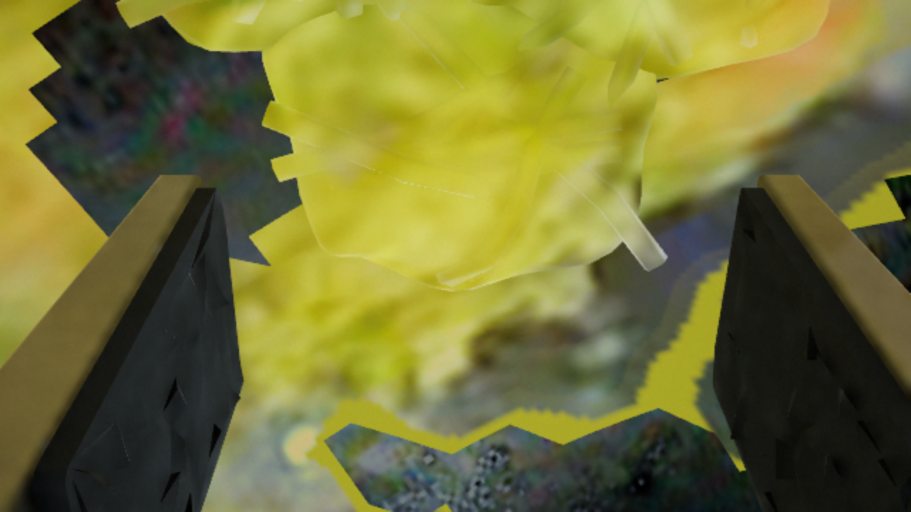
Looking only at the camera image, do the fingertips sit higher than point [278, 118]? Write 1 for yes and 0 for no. 0
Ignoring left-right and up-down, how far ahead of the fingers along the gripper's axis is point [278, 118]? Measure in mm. 31 millimetres
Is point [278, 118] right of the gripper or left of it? left
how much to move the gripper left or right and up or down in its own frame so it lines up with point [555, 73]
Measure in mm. right 11 millimetres, then up 12 millimetres
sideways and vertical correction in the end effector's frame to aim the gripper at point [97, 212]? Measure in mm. left 55 millimetres, then down 11 millimetres
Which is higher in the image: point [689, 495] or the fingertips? the fingertips
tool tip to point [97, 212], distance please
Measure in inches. 3 inches
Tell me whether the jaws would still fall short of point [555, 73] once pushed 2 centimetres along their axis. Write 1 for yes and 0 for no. 1
